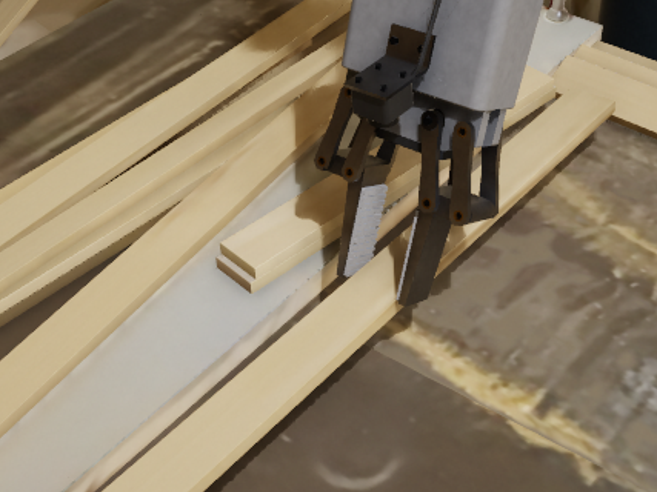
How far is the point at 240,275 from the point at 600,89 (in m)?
0.324

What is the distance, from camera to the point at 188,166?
2.481 ft

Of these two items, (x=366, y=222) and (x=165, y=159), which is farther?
(x=165, y=159)

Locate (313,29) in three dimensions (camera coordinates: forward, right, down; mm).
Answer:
(876, -12, -172)

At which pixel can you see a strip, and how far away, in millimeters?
(53, 360), 616 millimeters

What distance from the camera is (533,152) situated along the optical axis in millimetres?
714

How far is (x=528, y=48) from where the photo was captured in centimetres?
56.6

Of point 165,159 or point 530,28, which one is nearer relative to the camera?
point 530,28

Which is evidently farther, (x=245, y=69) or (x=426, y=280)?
(x=245, y=69)

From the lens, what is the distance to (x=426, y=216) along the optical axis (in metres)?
0.591

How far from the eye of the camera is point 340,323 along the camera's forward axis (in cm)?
60.5

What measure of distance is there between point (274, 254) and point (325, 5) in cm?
31.3

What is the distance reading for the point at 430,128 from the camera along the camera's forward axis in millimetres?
574

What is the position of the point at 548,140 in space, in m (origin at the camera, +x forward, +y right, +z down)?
(0.724, 0.144, -0.069)

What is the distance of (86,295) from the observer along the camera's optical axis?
0.654 meters

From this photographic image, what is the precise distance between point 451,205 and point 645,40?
0.520 m

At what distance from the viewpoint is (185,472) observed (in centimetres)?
53.2

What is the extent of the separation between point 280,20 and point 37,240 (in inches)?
11.72
